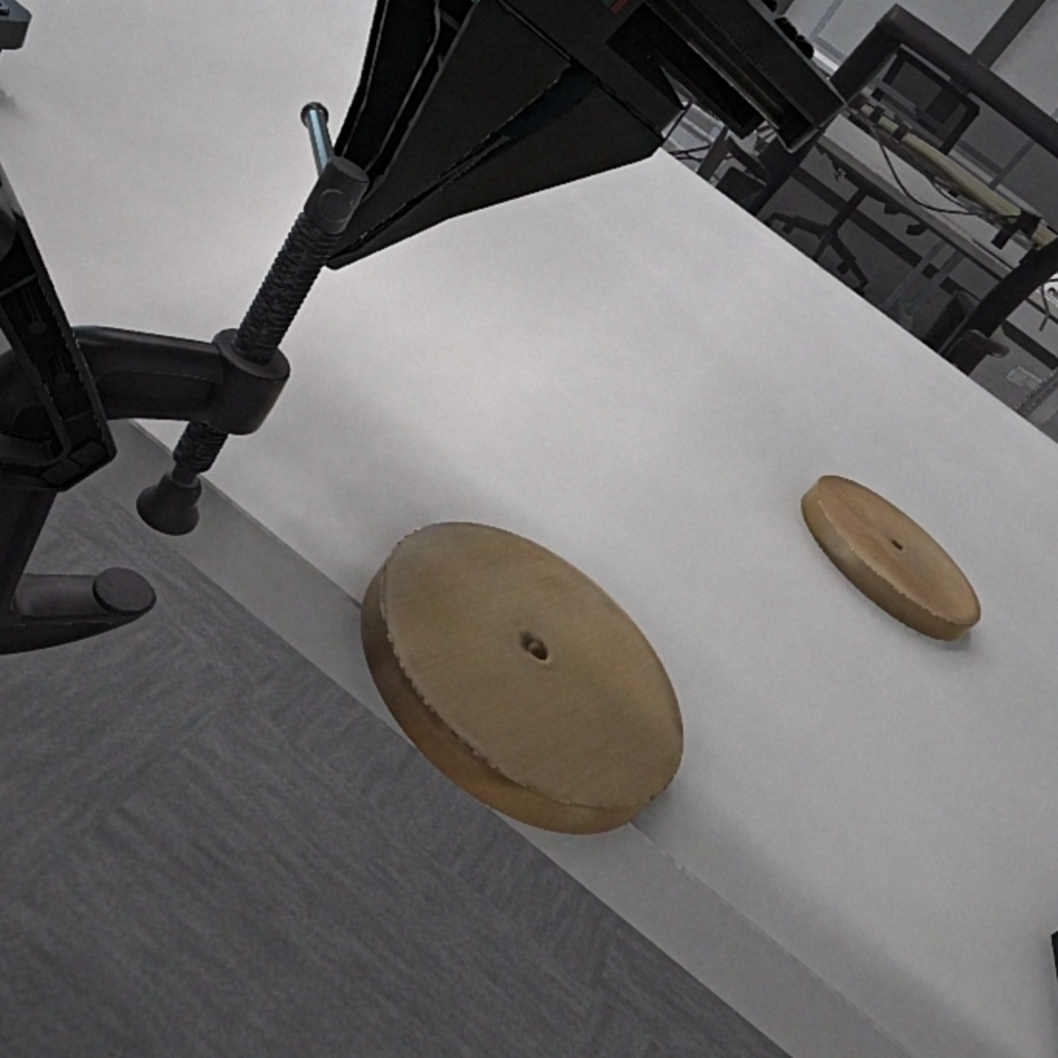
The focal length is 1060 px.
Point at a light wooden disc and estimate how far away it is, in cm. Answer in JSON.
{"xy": [871, 538], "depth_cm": 46.1}
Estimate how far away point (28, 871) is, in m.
0.91
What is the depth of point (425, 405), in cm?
35.8
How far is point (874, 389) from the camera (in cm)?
71.2
